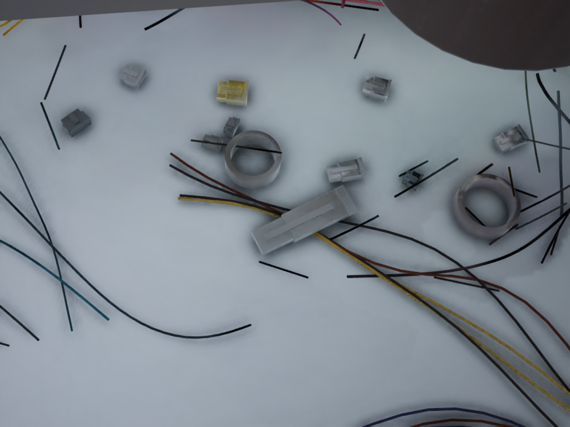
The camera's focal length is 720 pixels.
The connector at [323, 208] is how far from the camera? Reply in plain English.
Maybe 56.1 cm.

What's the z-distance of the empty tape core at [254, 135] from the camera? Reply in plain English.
Around 58.2 cm.

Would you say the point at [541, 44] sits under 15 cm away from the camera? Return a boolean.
false

